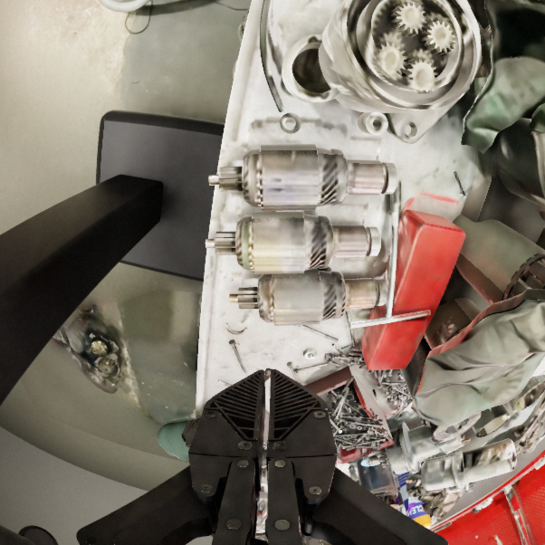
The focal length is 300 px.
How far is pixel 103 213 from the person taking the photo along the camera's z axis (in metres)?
0.589

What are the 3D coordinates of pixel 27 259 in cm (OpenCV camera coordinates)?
(-40.5, -1.1, 37.3)

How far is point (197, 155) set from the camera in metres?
0.854

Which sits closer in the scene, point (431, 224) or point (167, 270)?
point (431, 224)

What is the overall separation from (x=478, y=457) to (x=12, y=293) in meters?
0.756

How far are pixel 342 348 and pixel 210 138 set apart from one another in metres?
0.739

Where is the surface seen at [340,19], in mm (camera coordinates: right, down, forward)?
(35, -128, 108)

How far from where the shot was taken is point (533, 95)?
134 mm

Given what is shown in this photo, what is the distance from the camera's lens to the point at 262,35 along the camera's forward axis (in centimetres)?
16.2

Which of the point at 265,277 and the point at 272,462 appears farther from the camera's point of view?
the point at 265,277

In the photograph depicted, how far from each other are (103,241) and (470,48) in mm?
681

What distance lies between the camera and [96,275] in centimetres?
57.5

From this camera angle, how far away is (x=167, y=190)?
910 mm

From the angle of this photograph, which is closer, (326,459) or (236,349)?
(326,459)

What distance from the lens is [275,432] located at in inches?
4.12

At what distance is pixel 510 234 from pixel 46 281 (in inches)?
24.53

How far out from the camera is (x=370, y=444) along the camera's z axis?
1.300 ft

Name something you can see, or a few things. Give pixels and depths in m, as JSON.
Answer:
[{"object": "grey planetary gear housing", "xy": [415, 65], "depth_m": 0.117}, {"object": "starter armature", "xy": [262, 250], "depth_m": 0.246}]
